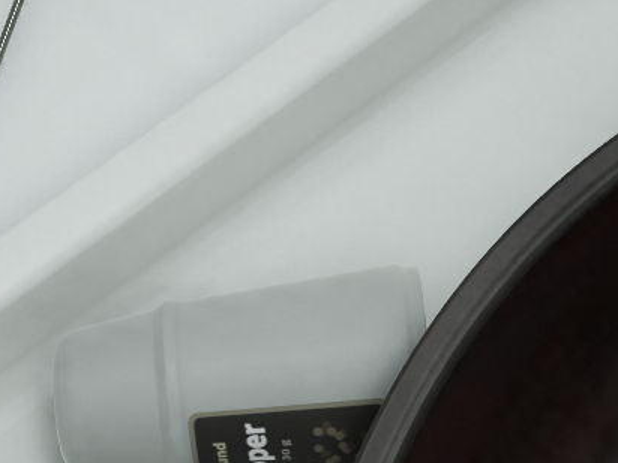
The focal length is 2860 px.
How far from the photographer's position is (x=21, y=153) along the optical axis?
0.60 metres

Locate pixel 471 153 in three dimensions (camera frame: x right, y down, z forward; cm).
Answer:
(3.4, -1.6, 59.0)

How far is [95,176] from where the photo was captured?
0.56m

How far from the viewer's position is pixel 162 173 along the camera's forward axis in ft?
1.84

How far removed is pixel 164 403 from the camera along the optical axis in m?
0.53

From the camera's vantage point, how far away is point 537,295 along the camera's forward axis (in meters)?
0.53

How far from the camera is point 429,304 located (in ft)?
1.89

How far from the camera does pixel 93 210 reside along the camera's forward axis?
0.56 metres

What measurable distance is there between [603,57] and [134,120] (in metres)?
0.10

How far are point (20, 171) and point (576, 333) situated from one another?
127mm

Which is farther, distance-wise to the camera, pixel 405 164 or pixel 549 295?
pixel 405 164

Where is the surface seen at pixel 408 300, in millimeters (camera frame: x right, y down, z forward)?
(19, 13, 533)

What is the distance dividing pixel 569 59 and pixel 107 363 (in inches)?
5.01

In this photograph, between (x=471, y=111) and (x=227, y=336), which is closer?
(x=227, y=336)

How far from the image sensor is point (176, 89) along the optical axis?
602 millimetres

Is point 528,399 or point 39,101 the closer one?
point 528,399

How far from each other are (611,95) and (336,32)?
0.06 meters
